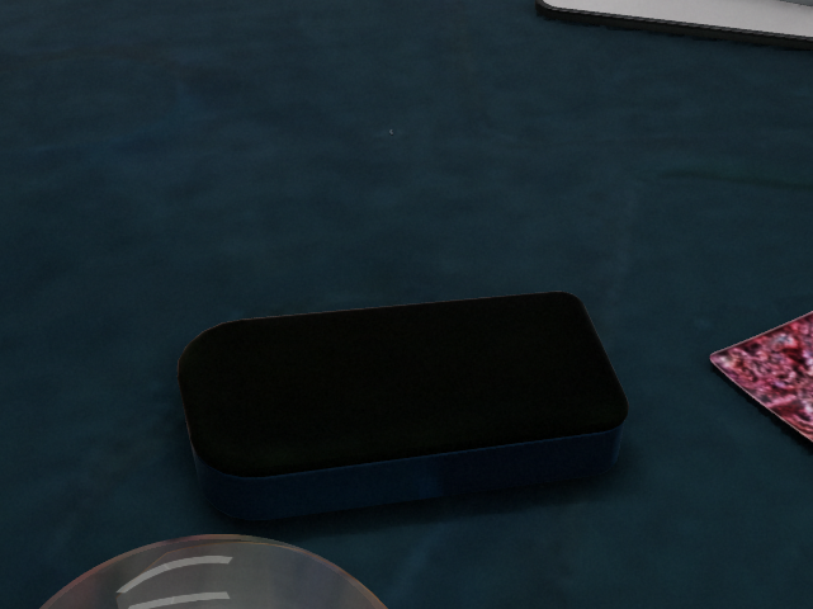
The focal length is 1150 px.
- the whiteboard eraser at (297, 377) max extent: 0.115m.
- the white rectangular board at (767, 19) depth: 0.499m.
